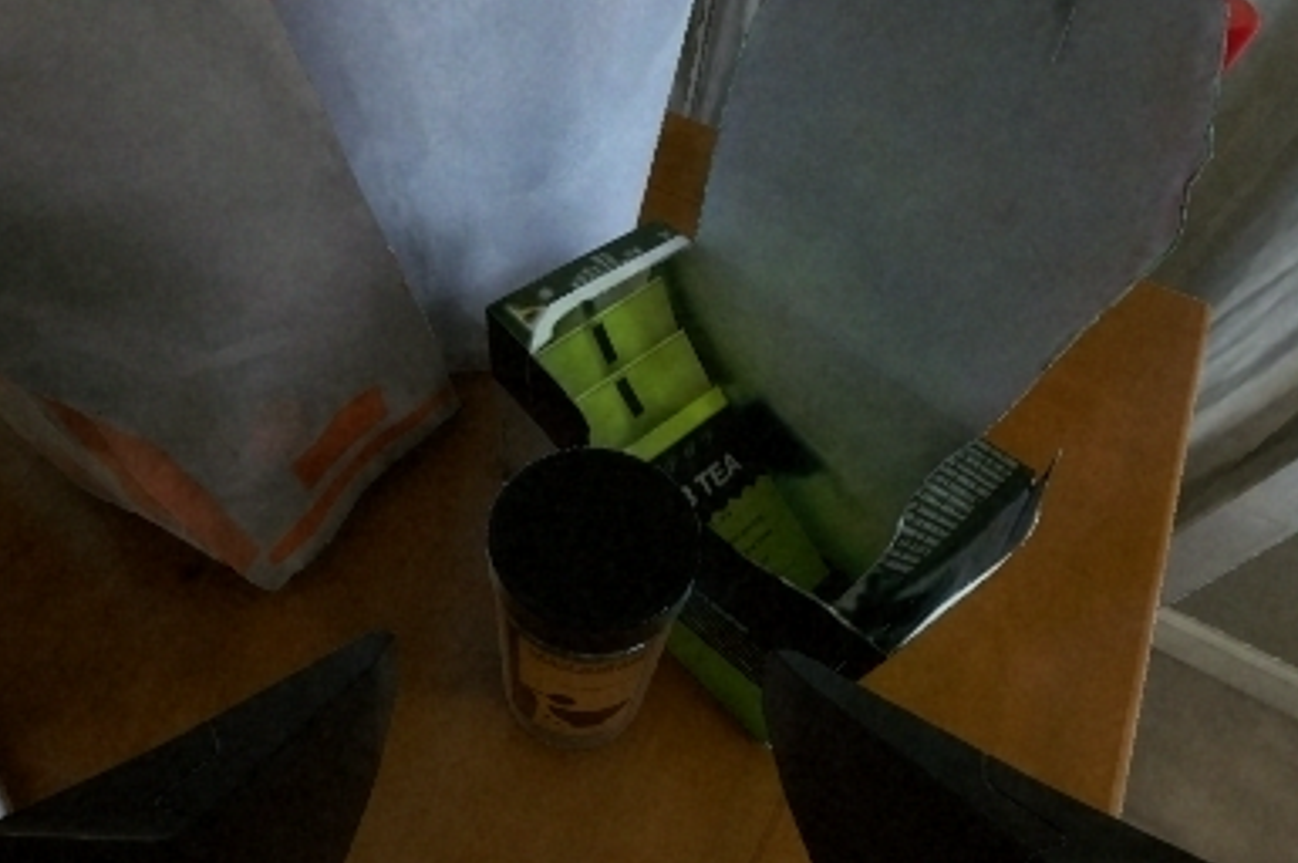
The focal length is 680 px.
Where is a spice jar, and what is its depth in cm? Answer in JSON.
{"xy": [571, 716], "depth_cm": 17.4}
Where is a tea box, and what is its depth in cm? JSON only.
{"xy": [925, 163], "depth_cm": 14.2}
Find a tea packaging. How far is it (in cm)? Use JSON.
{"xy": [649, 311], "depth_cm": 22.8}
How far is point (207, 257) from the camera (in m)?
0.162
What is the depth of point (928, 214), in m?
0.148
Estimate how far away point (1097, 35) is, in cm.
11.1
